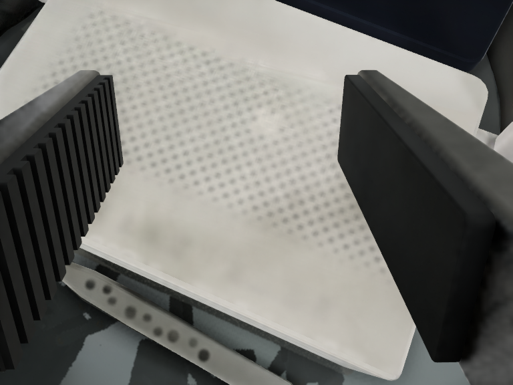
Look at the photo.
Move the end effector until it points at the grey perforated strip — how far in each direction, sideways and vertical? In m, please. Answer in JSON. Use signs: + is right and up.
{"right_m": -0.022, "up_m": -0.077}
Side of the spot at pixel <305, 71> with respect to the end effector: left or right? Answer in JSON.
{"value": "right"}
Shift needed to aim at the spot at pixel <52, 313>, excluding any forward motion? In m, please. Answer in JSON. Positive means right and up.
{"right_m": -0.062, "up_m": -0.077}
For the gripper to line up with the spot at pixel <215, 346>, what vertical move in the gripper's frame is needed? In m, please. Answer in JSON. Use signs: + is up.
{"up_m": -0.081}
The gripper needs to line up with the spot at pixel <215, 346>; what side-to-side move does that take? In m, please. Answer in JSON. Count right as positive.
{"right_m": -0.007}
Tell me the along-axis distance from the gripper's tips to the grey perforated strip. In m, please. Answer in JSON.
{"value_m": 0.013}
